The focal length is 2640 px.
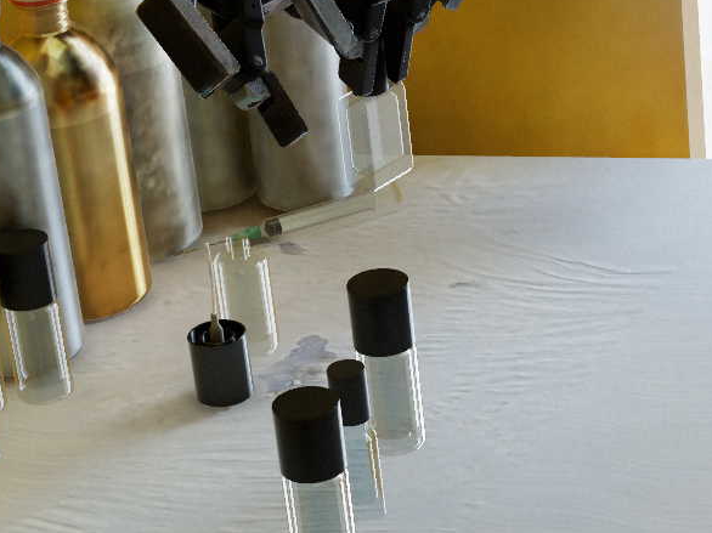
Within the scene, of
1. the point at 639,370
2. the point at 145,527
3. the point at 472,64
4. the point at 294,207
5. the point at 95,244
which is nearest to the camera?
the point at 145,527

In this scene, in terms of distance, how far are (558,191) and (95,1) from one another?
311 millimetres

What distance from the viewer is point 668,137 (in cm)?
172.9

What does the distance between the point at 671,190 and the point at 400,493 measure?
0.370 meters

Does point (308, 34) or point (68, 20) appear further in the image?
point (308, 34)

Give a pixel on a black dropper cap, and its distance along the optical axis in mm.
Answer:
(210, 358), 1414 mm

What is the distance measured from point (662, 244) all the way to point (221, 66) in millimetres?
324

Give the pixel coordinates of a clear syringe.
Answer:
(282, 222)

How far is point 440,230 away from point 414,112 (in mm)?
191

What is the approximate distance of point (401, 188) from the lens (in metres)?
1.659

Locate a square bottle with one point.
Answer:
(368,124)

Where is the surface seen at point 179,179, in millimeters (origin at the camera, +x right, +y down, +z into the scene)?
(-106, -53, 1590)

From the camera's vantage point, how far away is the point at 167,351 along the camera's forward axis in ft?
4.902

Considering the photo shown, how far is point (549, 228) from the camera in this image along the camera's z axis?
1.584m

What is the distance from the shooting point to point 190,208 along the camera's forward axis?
5.262 ft

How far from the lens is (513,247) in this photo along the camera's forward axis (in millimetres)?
1567

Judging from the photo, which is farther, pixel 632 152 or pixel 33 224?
pixel 632 152

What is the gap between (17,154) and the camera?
1.428m

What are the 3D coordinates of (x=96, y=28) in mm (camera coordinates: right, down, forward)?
(-151, -138, 1535)

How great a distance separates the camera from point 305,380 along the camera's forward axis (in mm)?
1446
